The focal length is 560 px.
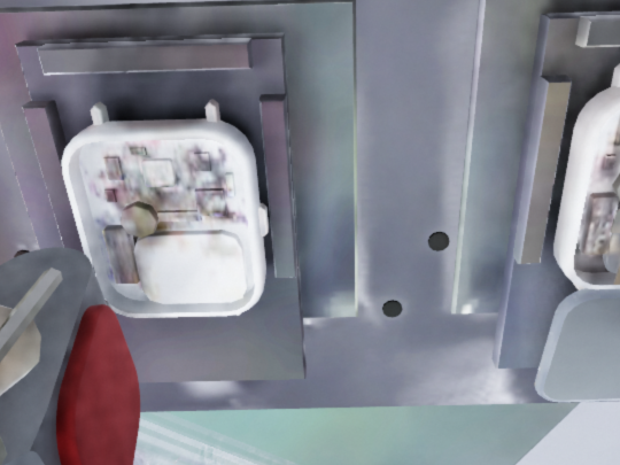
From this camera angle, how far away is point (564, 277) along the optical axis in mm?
130

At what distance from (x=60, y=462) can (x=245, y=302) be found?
0.169 feet

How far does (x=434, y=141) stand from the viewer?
122 mm

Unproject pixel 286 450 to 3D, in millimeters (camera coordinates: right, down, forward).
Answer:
(-12, 114, 294)

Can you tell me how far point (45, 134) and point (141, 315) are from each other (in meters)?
0.043

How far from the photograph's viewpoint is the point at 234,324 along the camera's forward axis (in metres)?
0.140

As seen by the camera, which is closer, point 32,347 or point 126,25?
point 32,347

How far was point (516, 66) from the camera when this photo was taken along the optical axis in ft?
0.363

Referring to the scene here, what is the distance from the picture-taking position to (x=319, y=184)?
12.5cm

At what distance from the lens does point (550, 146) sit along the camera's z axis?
11.0 cm

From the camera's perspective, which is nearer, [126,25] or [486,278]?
[126,25]

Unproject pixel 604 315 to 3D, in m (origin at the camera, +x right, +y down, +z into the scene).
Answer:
(0.066, 0.018, 0.122)

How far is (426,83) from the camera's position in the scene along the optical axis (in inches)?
4.54

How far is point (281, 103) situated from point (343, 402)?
9.3 cm

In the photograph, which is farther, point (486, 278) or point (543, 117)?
point (486, 278)

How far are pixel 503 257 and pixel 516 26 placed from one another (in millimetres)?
54

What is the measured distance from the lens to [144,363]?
14.7 cm
